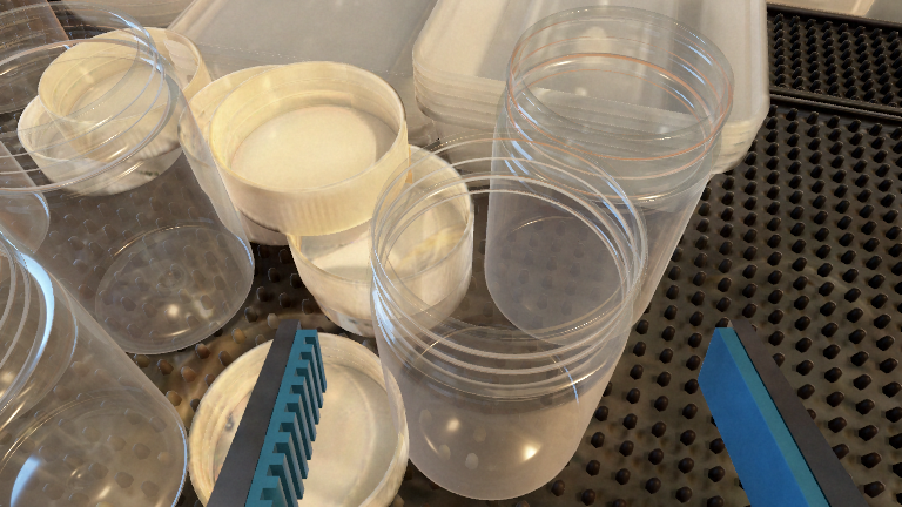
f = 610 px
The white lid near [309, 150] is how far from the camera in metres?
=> approximately 0.207 m
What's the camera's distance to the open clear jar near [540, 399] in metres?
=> approximately 0.124 m
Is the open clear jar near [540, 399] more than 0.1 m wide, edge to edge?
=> nope
